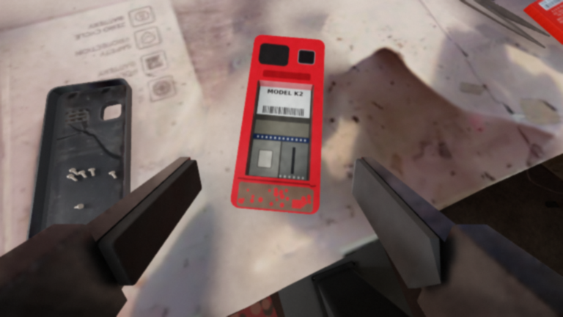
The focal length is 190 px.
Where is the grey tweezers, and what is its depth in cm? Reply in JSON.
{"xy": [487, 9], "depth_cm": 14.6}
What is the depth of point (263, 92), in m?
0.12
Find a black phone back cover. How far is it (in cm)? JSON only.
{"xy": [66, 140], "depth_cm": 11.7}
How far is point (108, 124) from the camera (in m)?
0.12
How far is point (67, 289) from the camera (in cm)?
3.3
